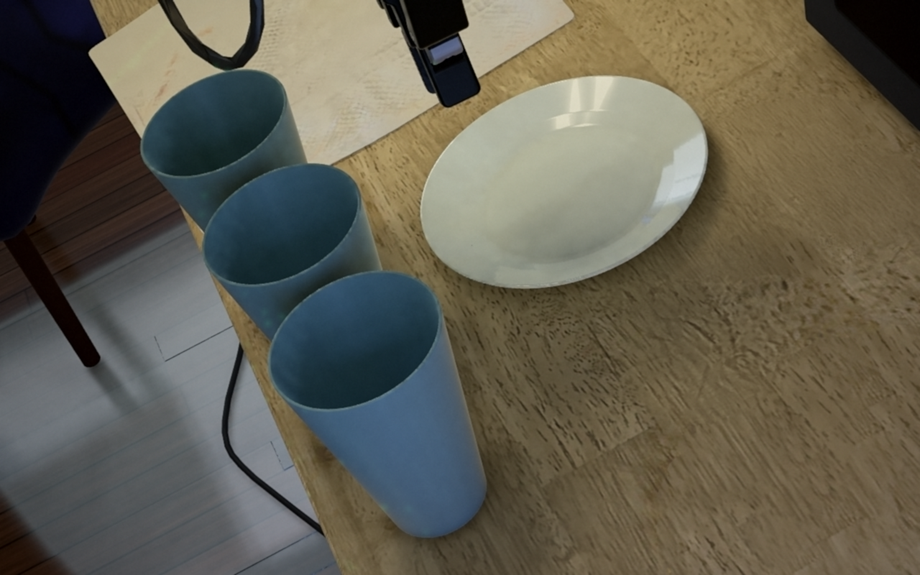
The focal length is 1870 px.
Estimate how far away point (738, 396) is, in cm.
95.3
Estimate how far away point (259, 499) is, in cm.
227.0
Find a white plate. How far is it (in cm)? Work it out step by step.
Pixel: (535, 188)
Edge pixels: (426, 241), (701, 123)
Size in pixels = √((701 - 426)² + (241 - 123)²) = 299 px
True size ≈ 17.2 cm
Depth = focal length × true size / size in pixels = 1870 × 17.2 / 299 = 107.6 cm
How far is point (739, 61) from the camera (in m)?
1.130
